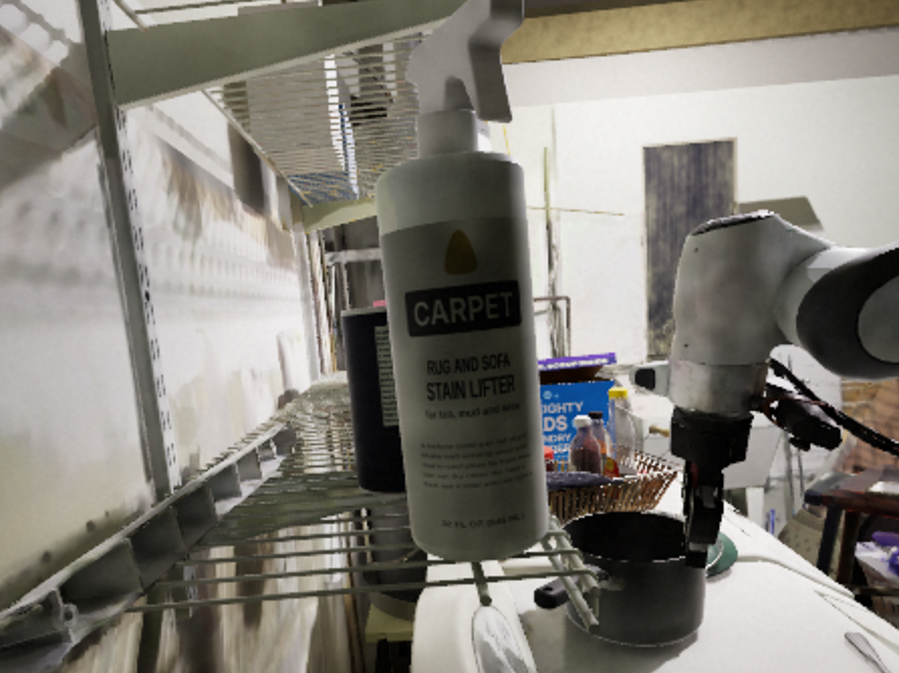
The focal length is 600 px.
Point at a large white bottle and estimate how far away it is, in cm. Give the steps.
Position in the image: (448, 385)
Endpoints: (446, 153), (483, 561)
Apparent span = √((483 − 446)² + (561 − 153)²) = 410 px
Physical span ≈ 20.1 cm
Distance from the camera = focal length × physical span ÷ apparent span = 600 × 20.1 ÷ 410 = 29.4 cm
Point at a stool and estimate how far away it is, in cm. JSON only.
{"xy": [851, 502], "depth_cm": 180.6}
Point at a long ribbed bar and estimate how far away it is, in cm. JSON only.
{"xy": [35, 643], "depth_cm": 26.2}
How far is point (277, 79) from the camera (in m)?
0.890
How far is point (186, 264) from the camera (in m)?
0.662
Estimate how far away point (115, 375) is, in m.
0.485
